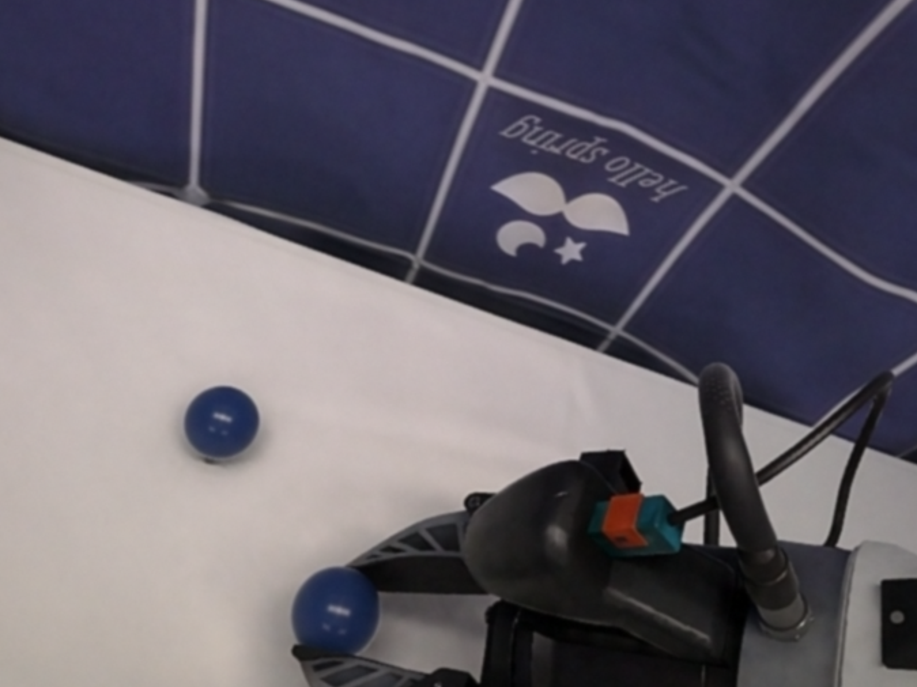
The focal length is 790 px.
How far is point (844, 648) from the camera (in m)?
0.17
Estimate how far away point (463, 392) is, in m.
0.46
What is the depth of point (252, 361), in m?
0.42
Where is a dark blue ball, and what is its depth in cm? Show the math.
Position in the image: (347, 595)
Opposite edges: (294, 599), (380, 617)
Size in pixels = √((380 − 294)² + (617 − 599)²) = 88 px
Physical size ≈ 3.3 cm
Distance = focal length × physical size ÷ size in pixels = 790 × 3.3 ÷ 88 = 29.6 cm
